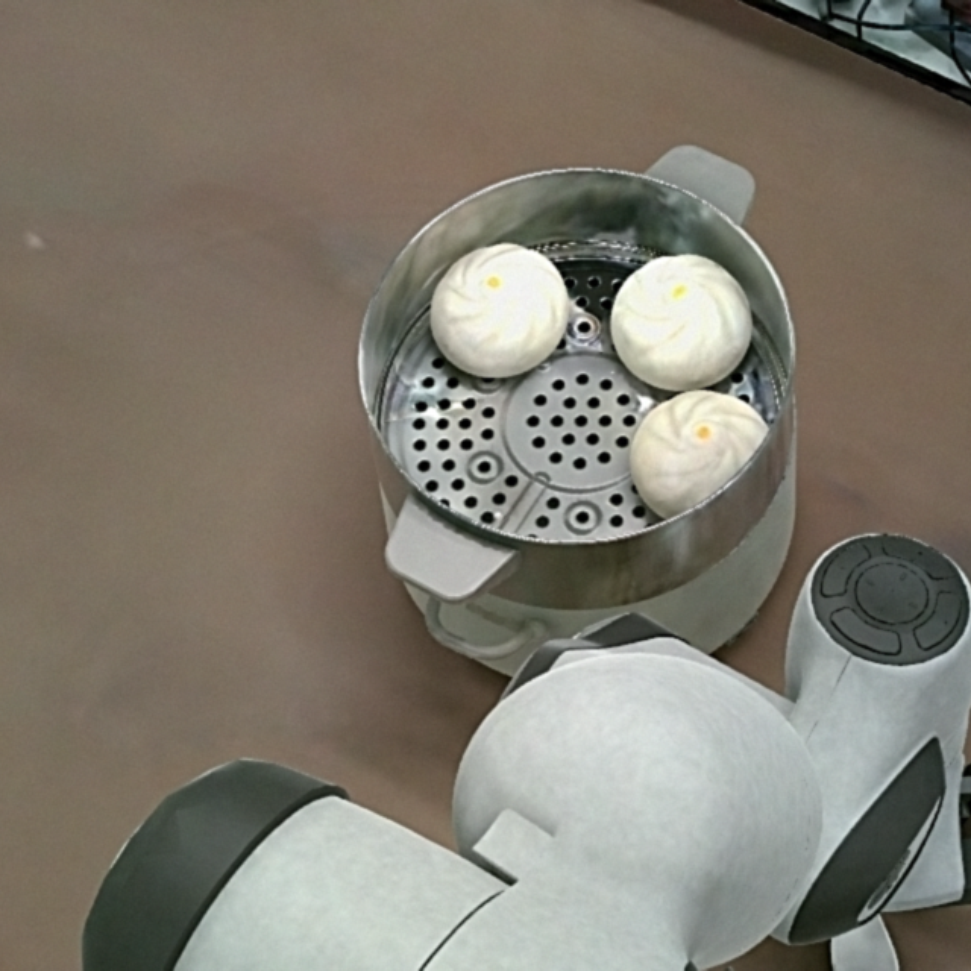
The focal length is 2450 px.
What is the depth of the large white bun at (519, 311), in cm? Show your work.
True size ≈ 7.9 cm
Endpoints: (431, 311), (568, 311)
Size in the image = 568 − 431 = 137 px
Depth = focal length × true size ÷ size in the image = 2450 × 7.9 ÷ 137 = 141.3 cm
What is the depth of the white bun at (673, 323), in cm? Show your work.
True size ≈ 8.0 cm
Endpoints: (611, 323), (752, 323)
Size in the image = 752 − 611 = 141 px
Depth = focal length × true size ÷ size in the image = 2450 × 8.0 ÷ 141 = 139.0 cm
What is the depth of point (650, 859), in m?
0.741
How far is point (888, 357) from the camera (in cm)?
155.5
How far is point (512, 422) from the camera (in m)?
1.401
